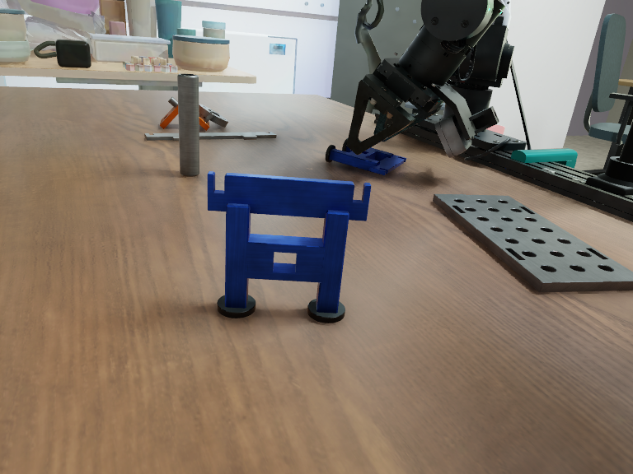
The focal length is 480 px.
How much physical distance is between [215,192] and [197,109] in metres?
0.26

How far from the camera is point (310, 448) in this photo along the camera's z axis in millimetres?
192

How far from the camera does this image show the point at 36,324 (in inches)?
9.86

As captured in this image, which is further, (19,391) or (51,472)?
(19,391)

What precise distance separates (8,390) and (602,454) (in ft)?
0.82

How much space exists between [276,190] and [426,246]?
178 mm

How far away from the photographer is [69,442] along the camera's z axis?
0.606ft

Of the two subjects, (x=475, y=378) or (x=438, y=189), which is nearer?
(x=475, y=378)

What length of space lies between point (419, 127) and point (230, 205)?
610 millimetres

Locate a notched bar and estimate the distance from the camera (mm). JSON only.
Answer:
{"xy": [239, 136], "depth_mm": 678}

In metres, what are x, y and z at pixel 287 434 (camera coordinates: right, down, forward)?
(-0.012, 0.081, 0.197)

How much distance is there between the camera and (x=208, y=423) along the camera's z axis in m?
0.20

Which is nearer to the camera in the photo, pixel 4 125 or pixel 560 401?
pixel 560 401

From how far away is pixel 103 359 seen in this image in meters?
0.23

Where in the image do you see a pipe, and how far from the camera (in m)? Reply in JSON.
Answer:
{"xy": [190, 155], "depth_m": 0.491}

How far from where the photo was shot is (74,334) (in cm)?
24.6

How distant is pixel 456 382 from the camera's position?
23.7 cm

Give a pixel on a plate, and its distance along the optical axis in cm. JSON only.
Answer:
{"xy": [579, 270], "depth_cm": 35.7}

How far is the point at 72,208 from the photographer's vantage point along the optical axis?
1.303 ft

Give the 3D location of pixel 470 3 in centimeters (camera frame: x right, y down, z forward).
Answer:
(13.2, -20.0, 41.5)
